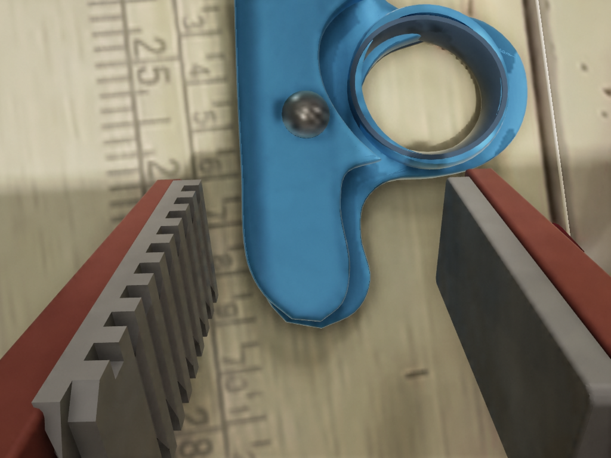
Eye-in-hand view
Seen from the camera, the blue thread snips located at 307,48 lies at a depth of 89 mm.
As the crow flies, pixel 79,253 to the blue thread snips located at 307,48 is 59 mm.
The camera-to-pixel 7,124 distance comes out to 96 mm.
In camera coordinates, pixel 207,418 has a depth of 97 mm.
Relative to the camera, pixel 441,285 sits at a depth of 74 mm.
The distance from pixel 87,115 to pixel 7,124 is 15 mm.
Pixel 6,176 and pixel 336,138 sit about 65 mm from each other.
